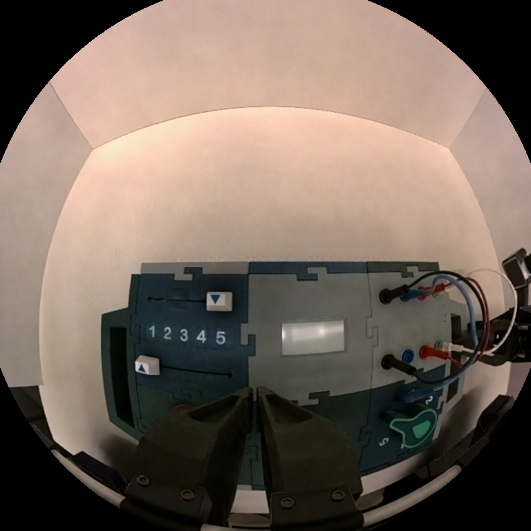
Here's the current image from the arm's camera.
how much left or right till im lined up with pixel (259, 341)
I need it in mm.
right by 2 mm
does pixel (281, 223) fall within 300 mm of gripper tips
yes
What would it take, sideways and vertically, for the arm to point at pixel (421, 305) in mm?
right by 153 mm, up by 44 mm
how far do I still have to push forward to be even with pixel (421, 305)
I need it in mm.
45 mm
